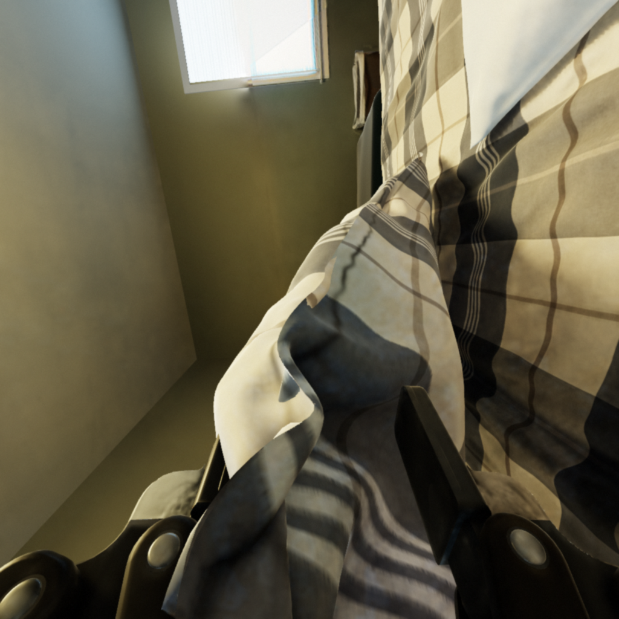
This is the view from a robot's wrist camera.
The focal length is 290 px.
i need the depth for the spot at pixel (395, 43)
[centimetres] Leave out the unit. 84.5
the depth at the spot at pixel (409, 263) in centimetres? Leave out the unit. 22.5
From where this photo was taken, how far away is the spot at pixel (334, 517) in centimetres? Leave out the unit. 6.5
Find the distance between the spot at pixel (540, 279) and the spot at pixel (561, 375). [centimetres] Leave out the unit. 11.6
From the camera, how far is the spot at pixel (540, 279) in centimetres? Leave out the unit. 35.1
Checking: how far is the spot at pixel (561, 375) from my camera right now in centimetres? Leave out the unit. 31.7
Find the distance between the spot at pixel (352, 398) and the camera. [centimetres] Leave out the unit. 8.9
Where along the depth axis is the spot at pixel (401, 408), counting from the camera in centimetres? Leave out the unit. 8.9
